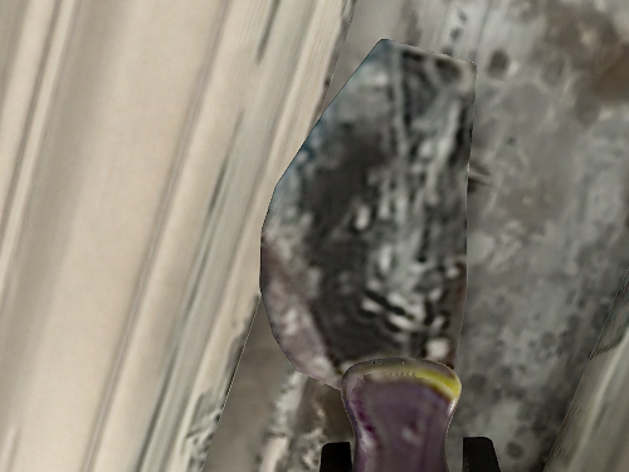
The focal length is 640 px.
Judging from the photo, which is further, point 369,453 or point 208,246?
point 208,246

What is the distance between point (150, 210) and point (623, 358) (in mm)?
154

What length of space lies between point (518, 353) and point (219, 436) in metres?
0.109

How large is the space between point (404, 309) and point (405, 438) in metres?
0.032

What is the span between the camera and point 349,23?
0.659ft

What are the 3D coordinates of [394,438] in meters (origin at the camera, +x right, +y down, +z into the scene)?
(0.020, 0.050, 0.154)

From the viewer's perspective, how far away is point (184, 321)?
21.0cm

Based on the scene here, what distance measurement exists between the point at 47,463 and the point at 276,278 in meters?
0.104

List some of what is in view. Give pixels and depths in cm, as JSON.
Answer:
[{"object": "purple handled scraper", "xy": [366, 205], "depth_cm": 15.8}]

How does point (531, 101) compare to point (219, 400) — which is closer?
point (531, 101)

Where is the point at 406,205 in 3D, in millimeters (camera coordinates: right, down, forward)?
(23, -7, 156)

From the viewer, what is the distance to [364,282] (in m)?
0.161

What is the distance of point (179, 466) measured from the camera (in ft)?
0.709

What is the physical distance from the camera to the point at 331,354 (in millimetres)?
165

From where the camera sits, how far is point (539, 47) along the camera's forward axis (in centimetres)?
19.7

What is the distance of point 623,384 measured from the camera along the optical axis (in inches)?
7.75

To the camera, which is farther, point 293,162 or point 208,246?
point 208,246

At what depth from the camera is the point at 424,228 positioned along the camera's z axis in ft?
0.511
